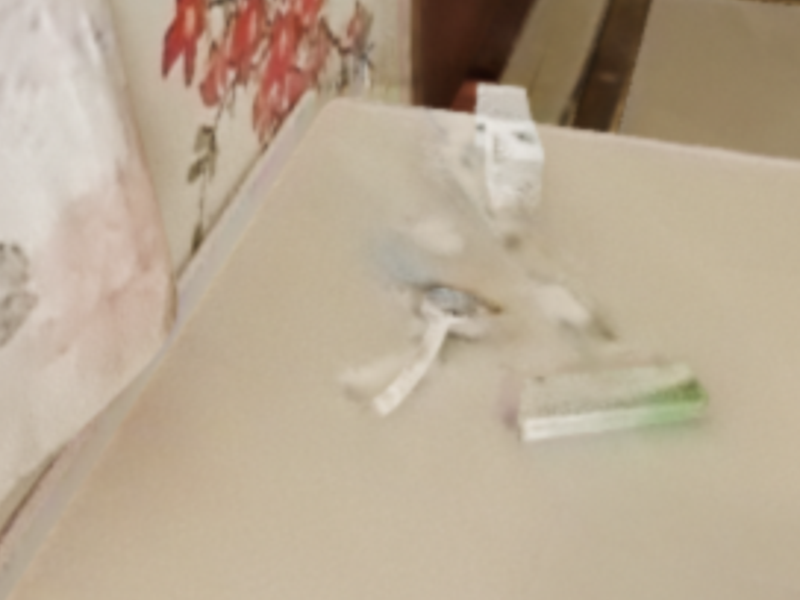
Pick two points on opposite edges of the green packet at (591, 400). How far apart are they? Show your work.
Physical size ≈ 11.1 cm
Edge pixels: (521, 410), (702, 386)
Apparent size = √((702 − 521)² + (410 − 386)²) = 183 px
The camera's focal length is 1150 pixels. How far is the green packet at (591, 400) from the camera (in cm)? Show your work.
Distance from the camera = focal length × physical size / apparent size = 1150 × 11.1 / 183 = 69.8 cm
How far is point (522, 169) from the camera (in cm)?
82.5
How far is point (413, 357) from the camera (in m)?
0.728
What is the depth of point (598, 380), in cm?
69.5
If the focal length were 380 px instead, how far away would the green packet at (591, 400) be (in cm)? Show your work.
Distance from the camera = focal length × physical size / apparent size = 380 × 11.1 / 183 = 23.0 cm
